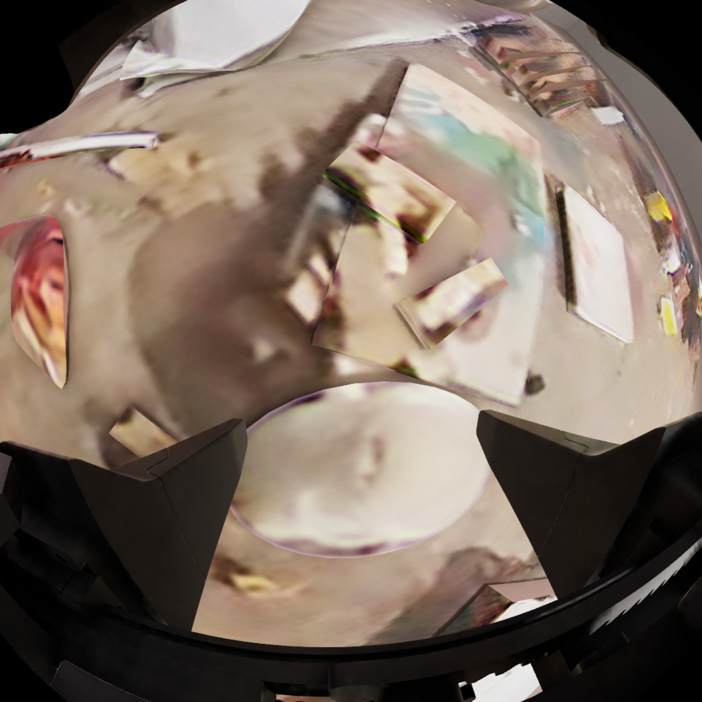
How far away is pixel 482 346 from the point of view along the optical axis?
28.3 cm

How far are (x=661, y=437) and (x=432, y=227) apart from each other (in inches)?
10.11

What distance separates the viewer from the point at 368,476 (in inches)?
9.44

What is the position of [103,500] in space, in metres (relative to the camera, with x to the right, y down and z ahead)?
(-0.041, 0.025, 0.036)

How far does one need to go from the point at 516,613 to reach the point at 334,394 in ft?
1.116

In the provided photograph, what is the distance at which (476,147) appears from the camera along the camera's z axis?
32.0 cm

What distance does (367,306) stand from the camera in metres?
0.249

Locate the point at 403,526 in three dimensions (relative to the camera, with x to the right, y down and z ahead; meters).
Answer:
(0.046, 0.154, 0.241)

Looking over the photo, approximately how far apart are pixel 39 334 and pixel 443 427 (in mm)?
352

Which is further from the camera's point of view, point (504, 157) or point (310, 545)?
point (504, 157)

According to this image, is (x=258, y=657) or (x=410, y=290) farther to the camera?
(x=410, y=290)

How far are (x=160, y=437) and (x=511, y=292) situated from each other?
357 mm

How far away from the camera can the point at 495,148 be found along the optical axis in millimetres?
333

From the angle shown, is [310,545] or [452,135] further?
[452,135]

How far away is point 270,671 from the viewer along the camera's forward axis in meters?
0.025

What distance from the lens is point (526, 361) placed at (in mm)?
302

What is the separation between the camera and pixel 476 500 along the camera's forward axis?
25.7 cm
